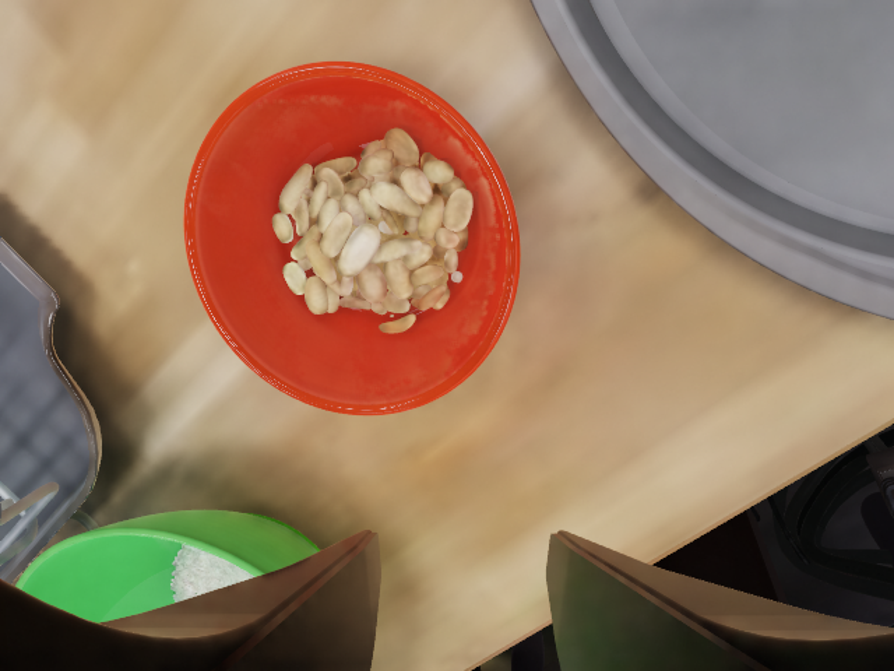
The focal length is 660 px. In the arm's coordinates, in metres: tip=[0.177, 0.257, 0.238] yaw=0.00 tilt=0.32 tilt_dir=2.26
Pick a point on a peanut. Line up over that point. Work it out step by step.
Peanut: at (301, 179)
Where the gripper would land: (534, 314)
Offset right in the image ≈ -0.083 m
Offset up in the image ≈ 0.051 m
Image right, in the arm's axes = (cos(yaw), sin(yaw)) = (cos(0.00), sin(0.00)) = (1.000, 0.000)
Image up, in the arm's axes = (-sin(yaw), cos(yaw)) = (0.000, 1.000)
Move = offset right × image right + offset up × image up = -0.083 × (1.000, 0.000) + 0.051 × (0.000, 1.000) = (-0.083, 0.051) m
Target = tip + move = (0.177, 0.257) + (-0.083, 0.051) = (0.094, 0.308) m
Length of the move = √((-0.083)² + 0.051²) = 0.097 m
Lined up before moving (within 0.02 m)? 0.097 ≥ 0.02, so no
